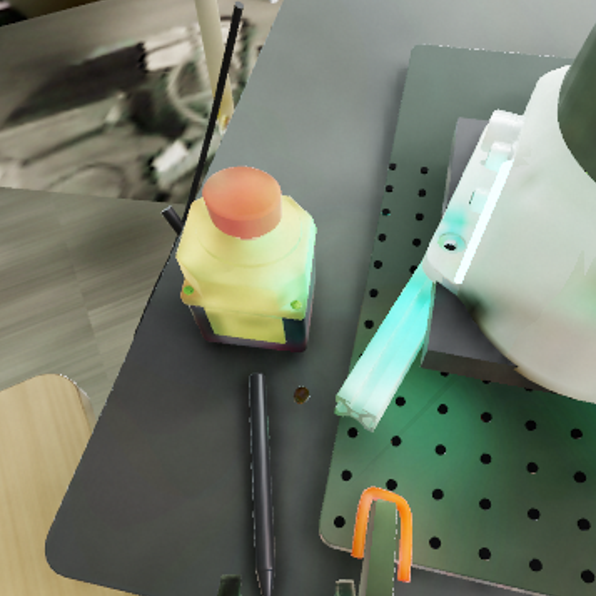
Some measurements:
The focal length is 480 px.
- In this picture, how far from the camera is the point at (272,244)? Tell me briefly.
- Looks like 280mm.
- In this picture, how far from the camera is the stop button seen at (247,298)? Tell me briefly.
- Looks like 274mm.
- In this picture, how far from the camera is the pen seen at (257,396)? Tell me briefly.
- Looks like 292mm.
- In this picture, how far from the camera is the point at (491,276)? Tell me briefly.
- Looks like 245mm.
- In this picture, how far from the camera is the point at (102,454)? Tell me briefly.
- Looks like 285mm.
